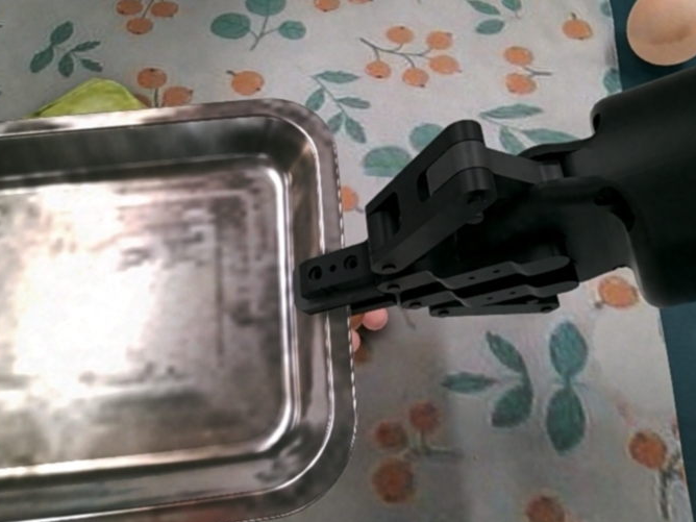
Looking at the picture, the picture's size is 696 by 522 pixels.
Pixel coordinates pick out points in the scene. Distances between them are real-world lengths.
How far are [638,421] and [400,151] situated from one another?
0.769ft

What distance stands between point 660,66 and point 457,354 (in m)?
0.31

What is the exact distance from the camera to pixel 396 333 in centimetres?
37.0

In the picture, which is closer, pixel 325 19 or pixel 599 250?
pixel 599 250

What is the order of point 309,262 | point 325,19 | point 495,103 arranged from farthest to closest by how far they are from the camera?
point 325,19, point 495,103, point 309,262

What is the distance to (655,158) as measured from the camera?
0.17 m

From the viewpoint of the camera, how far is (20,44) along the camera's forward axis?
1.532 ft

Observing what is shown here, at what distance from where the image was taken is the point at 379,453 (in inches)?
13.30

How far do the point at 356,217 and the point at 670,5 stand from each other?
0.916 ft

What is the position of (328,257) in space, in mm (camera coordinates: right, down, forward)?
(-8, -1, 236)

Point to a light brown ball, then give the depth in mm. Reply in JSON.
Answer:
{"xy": [663, 18], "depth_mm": 435}

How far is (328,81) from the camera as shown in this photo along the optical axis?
0.46 meters

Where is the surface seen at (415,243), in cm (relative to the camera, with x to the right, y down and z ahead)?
(2.2, -0.6, 19.2)

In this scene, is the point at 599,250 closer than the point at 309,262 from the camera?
Yes

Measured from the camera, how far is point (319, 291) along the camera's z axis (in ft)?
0.77

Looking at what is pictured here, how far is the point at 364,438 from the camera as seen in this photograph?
341 millimetres

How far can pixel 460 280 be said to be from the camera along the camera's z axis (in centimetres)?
21.1

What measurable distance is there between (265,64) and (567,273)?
0.33m
